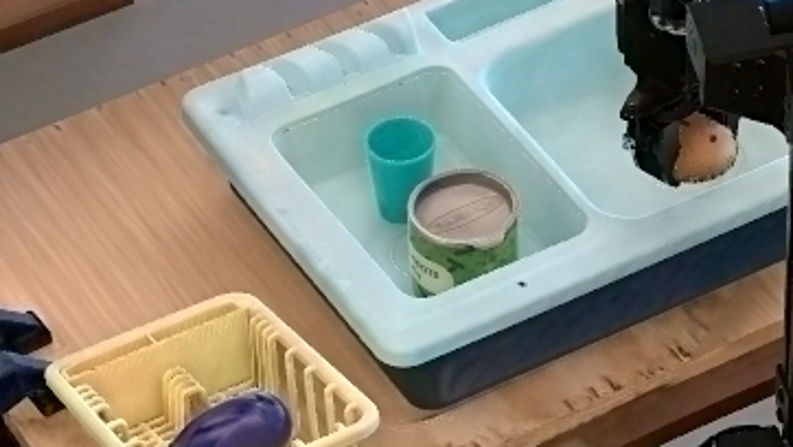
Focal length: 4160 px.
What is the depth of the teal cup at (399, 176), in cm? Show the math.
Actual size ≈ 6.4 cm
Edges: (399, 116), (399, 225)
Size in pixels = 225 - 116 = 109 px
Distance from the camera = focal length · actual size / size in pixels = 4160 · 6.4 / 109 = 244.3 cm
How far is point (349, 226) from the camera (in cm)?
243.3
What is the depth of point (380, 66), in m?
2.457
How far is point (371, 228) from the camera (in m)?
2.432
